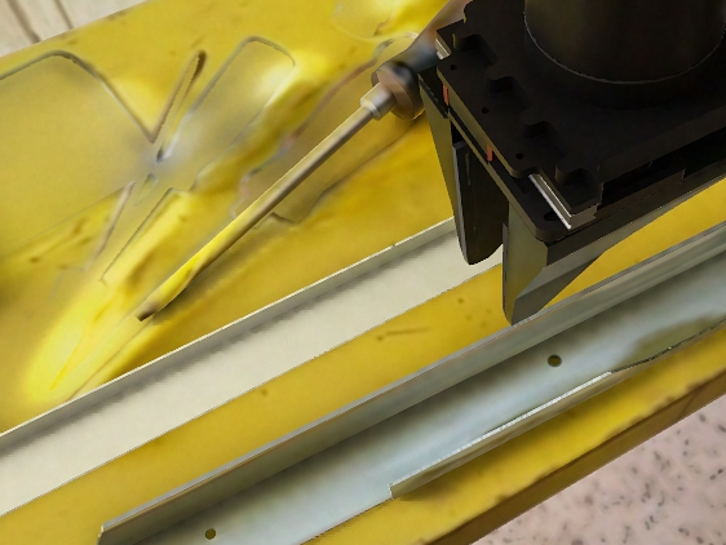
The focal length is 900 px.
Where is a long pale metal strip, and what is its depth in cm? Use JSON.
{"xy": [306, 317], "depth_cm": 40.4}
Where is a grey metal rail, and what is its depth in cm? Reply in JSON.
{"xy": [366, 441], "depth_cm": 37.2}
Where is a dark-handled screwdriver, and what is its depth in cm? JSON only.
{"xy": [398, 98], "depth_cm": 44.5}
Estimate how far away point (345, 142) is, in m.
0.440
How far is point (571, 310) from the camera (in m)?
0.384
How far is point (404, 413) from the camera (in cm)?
37.7
